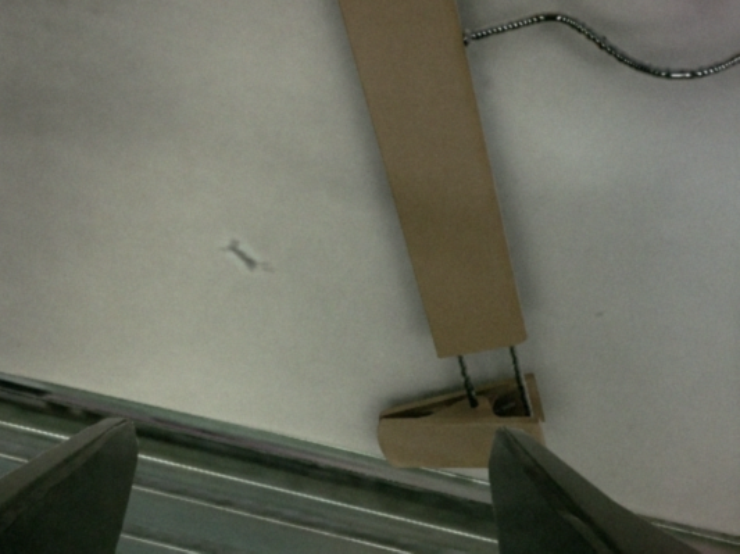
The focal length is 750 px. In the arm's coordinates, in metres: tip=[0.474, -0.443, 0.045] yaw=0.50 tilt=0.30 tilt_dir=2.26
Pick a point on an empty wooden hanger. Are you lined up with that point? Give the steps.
Empty wooden hanger: pixel (432, 131)
Where the gripper would land: (343, 198)
Error right in the picture ≈ 0.025 m
Error up in the picture ≈ 0.029 m
Picture right, in the arm's axes = (cos(yaw), sin(yaw)) = (cos(0.50), sin(0.50)) = (0.878, 0.479)
Picture up, in the arm's axes = (-sin(yaw), cos(yaw)) = (-0.479, 0.878)
Move = error right × picture right + error up × picture up = 0.025 × (0.878, 0.479) + 0.029 × (-0.479, 0.878) = (0.008, 0.037) m
New position = tip + move = (0.474, -0.443) + (0.008, 0.037) = (0.482, -0.406) m
Distance to move = √(0.008² + 0.037²) = 0.038 m
Lined up (within 0.02 m)? 0.038 ≥ 0.02, so no
